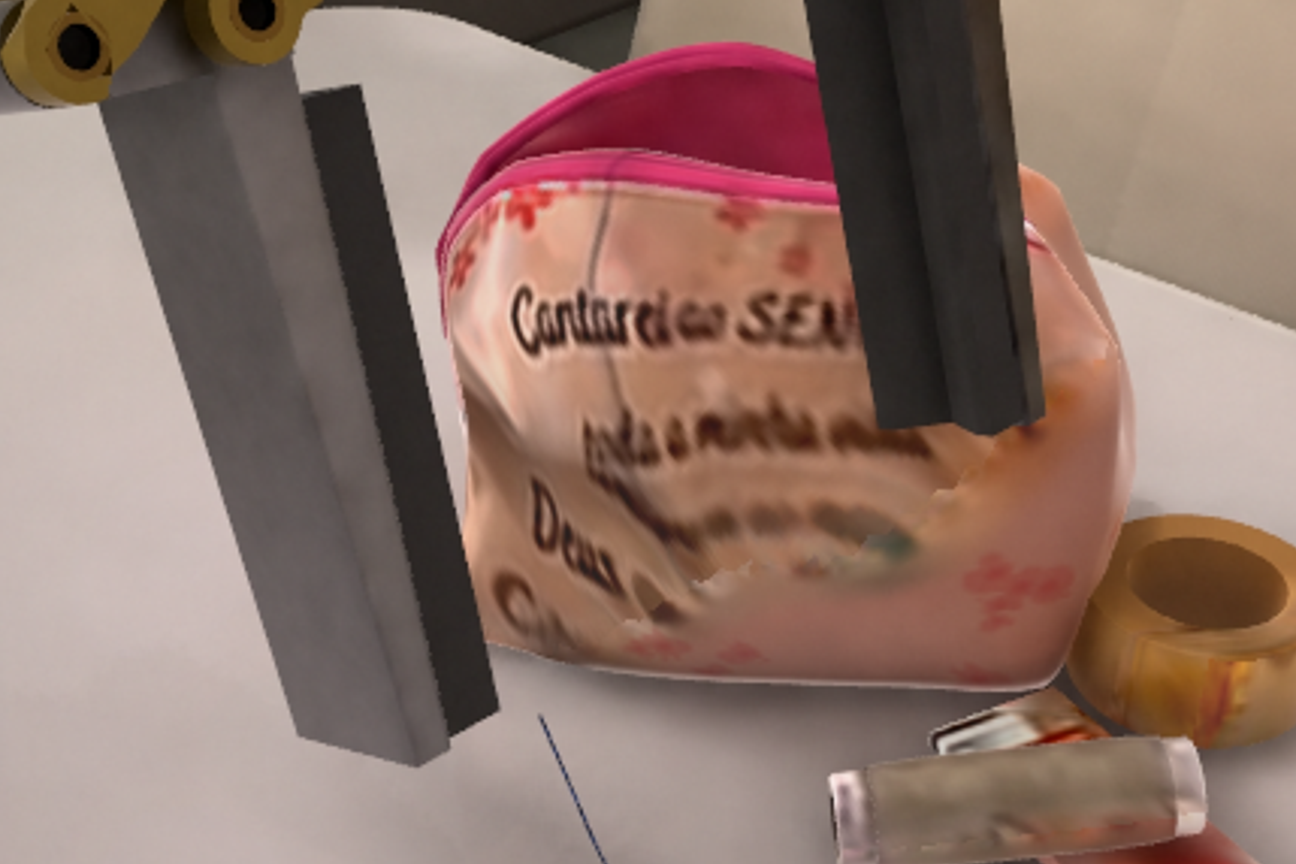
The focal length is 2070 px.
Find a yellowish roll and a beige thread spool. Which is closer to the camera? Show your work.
Yellowish roll: at (1194, 611), depth ≈ 38.9 cm
Beige thread spool: at (1137, 799), depth ≈ 32.2 cm
Depths: 32.2 < 38.9
Closer to the camera: beige thread spool
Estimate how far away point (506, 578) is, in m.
0.370
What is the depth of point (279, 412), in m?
0.203
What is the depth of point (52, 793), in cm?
34.1
